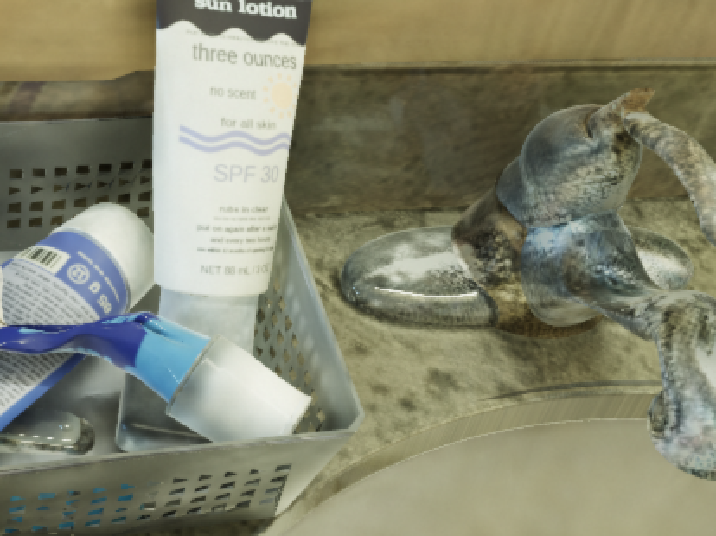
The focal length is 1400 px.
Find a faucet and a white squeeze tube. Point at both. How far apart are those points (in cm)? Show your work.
Faucet: at (550, 180), depth ≈ 52.4 cm
White squeeze tube: at (208, 66), depth ≈ 48.2 cm
Offset in the image plane ≈ 13.2 cm
Depth offset = 52.4 - 48.2 = 4.2 cm
Straight-line distance = sqrt(offset in the image plane^2 + depth offset^2) = sqrt(13.2^2 + 4.2^2) = 13.9 cm
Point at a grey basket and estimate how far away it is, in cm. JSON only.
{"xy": [230, 490], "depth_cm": 44.7}
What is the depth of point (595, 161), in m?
0.513
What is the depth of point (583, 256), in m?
0.520
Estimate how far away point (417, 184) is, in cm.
59.4
